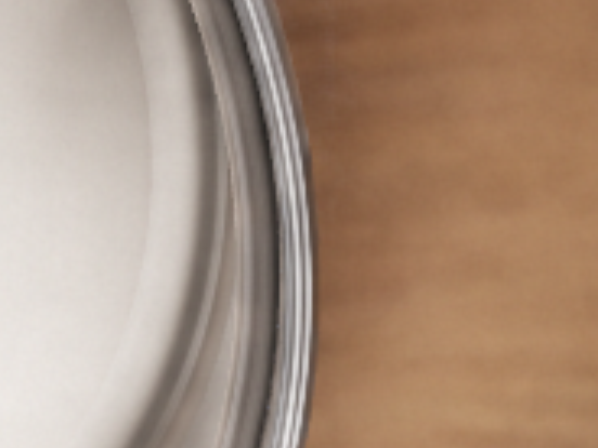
The depth of the spot at (53, 284) is 13.4 cm.
Measured from the camera, the spot at (141, 167) is 13.2 cm away.
The Euclidean distance from the spot at (346, 397) to the spot at (524, 112) measures 2.4 cm.
